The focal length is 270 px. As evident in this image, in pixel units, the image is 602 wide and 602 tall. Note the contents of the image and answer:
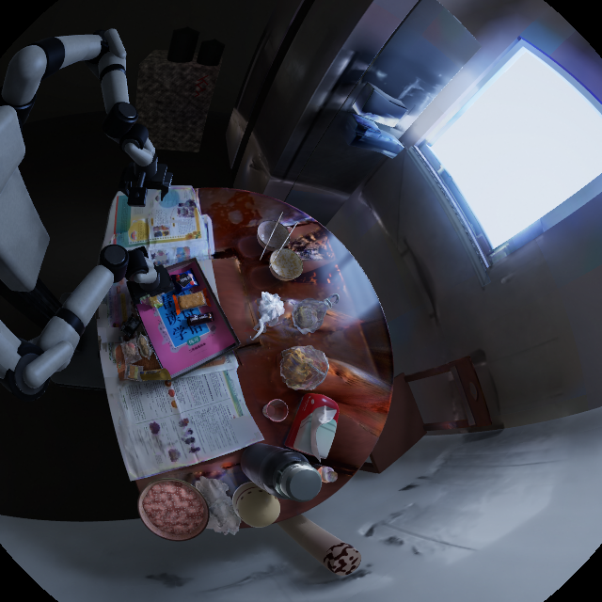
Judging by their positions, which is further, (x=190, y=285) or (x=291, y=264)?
(x=291, y=264)

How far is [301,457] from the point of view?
48.1cm

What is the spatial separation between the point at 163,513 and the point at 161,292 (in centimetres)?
57.7

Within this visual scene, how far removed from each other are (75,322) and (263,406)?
54.3 cm

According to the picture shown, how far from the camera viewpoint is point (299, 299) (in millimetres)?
917

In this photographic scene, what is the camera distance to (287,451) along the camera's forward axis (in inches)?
19.37

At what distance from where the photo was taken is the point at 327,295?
3.200 ft

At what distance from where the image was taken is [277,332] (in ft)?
2.733

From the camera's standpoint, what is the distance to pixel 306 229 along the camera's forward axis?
41.90 inches

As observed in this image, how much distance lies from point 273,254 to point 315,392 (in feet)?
1.551

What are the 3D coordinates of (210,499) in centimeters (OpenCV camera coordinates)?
(-23.8, 52.0, 53.7)

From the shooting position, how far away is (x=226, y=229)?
905 mm

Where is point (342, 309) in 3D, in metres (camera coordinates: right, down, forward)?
(0.155, 0.033, 0.979)

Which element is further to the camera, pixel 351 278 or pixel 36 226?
pixel 351 278

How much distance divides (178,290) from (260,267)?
0.295 metres

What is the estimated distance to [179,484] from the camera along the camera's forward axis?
50.1 cm

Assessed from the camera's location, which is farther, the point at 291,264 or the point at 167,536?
the point at 291,264
